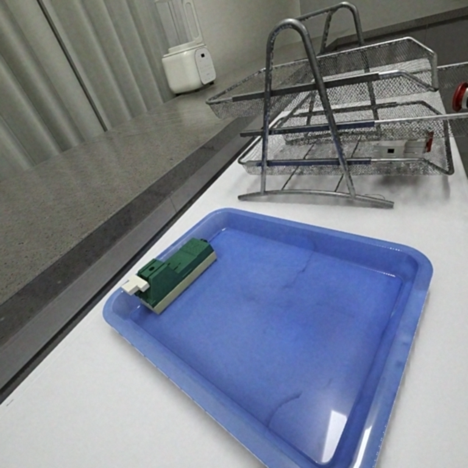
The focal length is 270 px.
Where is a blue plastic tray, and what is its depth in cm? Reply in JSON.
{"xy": [314, 390], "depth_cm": 23.2}
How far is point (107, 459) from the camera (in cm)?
23.1
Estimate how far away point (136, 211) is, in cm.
43.6
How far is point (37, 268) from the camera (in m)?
0.329
